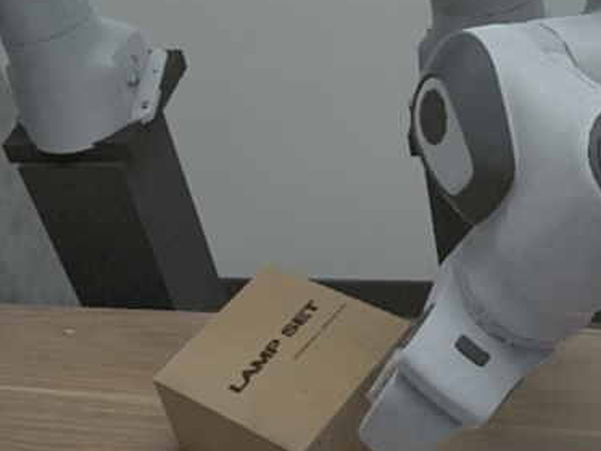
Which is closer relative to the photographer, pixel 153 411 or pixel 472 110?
pixel 472 110

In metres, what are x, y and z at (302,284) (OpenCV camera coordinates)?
(0.001, 0.049, 0.870)

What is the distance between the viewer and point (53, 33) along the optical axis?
1147 millimetres

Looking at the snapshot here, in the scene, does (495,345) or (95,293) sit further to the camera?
(95,293)

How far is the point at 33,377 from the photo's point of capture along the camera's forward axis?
38.32 inches

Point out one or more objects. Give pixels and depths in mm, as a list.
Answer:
- brown cardboard box (297, 392): 779 mm

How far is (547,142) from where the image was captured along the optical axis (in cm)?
53.8

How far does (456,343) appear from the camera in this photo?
60.7cm

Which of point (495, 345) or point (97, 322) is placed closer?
point (495, 345)

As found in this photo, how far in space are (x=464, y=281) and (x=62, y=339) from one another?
1.706ft

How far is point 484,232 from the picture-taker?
595 mm

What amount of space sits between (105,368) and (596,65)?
55.9 cm

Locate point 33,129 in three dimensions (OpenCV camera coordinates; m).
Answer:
(-0.319, -0.114, 1.237)

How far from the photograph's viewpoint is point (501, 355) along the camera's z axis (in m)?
0.61

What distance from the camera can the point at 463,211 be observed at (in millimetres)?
591

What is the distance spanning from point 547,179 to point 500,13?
19.75 inches

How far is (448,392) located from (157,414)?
37.9cm

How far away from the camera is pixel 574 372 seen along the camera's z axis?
85.3 cm
